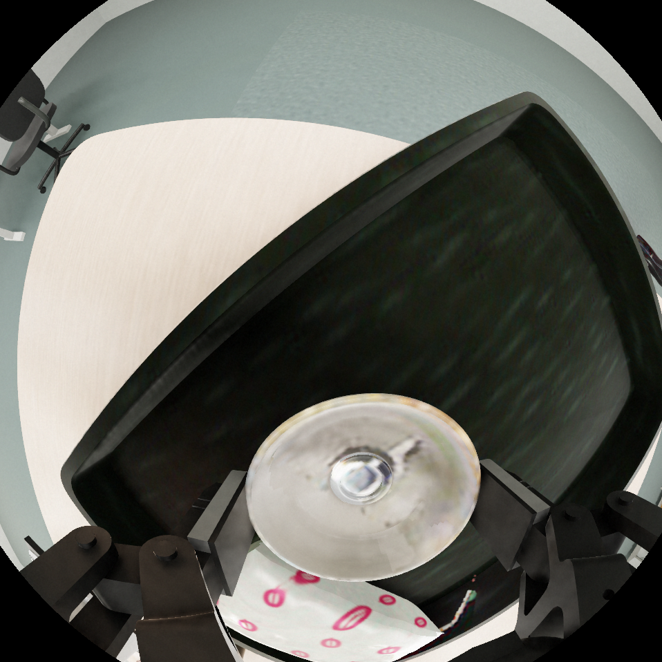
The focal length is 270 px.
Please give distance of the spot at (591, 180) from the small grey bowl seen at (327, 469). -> 0.211 m.
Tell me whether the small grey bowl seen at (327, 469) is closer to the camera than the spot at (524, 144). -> Yes.
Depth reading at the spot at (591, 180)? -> 0.090 m.
